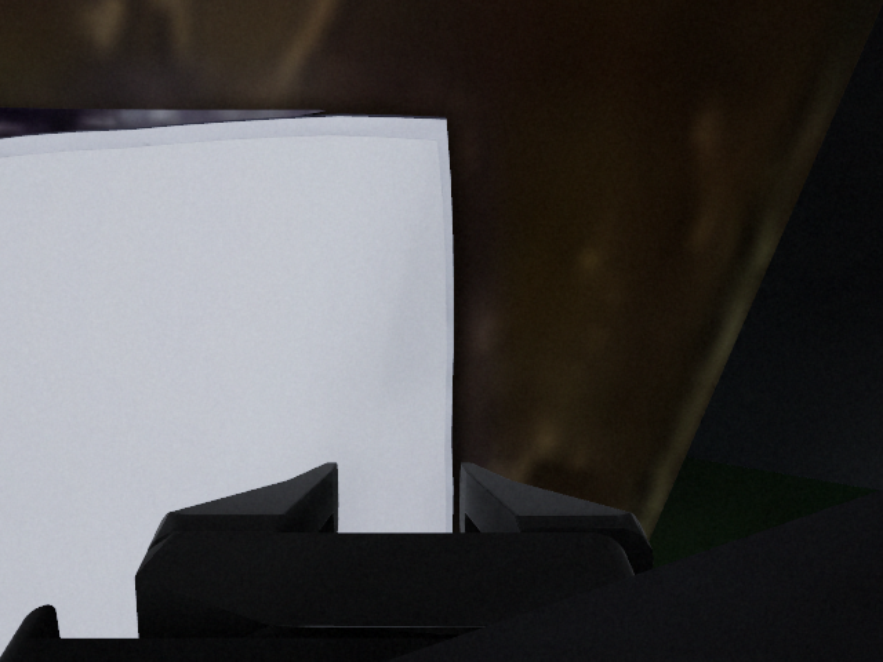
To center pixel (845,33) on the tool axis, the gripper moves 0.108 metres right and 0.103 metres up.
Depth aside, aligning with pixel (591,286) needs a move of 0.052 metres right and 0.038 metres up.
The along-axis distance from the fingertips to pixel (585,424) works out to 0.042 metres.
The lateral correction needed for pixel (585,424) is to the right.
